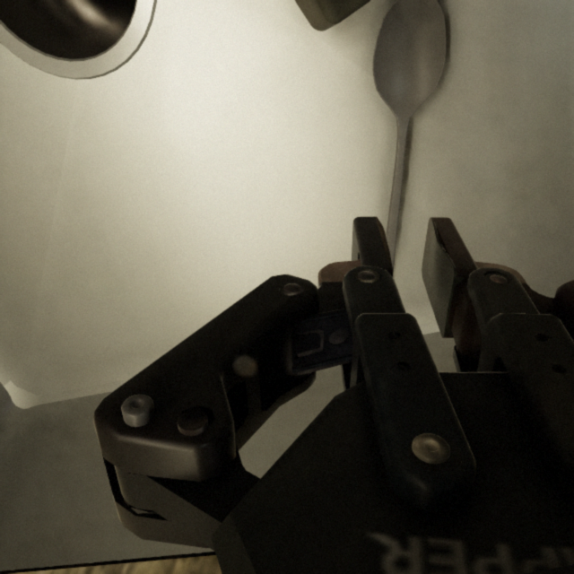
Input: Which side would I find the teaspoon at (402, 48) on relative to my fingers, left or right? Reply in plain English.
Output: Measured against the claw, the teaspoon lies right.
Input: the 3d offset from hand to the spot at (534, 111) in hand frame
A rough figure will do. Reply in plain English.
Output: Your fingertips get to the spot at (534, 111) if you move the hand 8 centimeters to the right, 2 centimeters up and 10 centimeters forward.
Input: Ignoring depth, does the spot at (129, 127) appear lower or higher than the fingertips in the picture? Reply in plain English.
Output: The spot at (129, 127) is higher in the picture.
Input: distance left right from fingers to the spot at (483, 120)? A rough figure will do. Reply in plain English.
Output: I need to move sideways to line up with the spot at (483, 120), and the move is 5 centimeters to the right.
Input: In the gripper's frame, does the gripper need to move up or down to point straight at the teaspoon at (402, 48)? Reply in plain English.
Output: To aim directly at the teaspoon at (402, 48), the end effector must shift, in its own frame, up.
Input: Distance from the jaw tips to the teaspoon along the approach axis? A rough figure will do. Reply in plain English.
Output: The axial distance from the jaws to the teaspoon is 11 centimeters.
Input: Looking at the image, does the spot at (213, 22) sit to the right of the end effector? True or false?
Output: false
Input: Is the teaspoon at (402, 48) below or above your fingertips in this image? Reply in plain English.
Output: The teaspoon at (402, 48) appears above the fingertips in the image.
